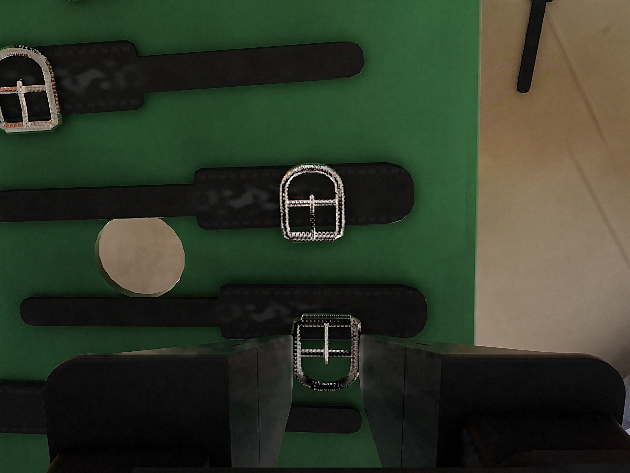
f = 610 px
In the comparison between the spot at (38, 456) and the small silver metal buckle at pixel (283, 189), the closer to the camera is the small silver metal buckle at pixel (283, 189).
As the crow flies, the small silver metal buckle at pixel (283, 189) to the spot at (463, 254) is six centimetres.
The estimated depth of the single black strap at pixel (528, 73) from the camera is forty-four centimetres.
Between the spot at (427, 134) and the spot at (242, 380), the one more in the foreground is the spot at (242, 380).
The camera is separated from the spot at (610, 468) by eight centimetres.
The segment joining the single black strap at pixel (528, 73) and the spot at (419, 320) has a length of thirty-one centimetres.
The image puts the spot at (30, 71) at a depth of seventeen centimetres.
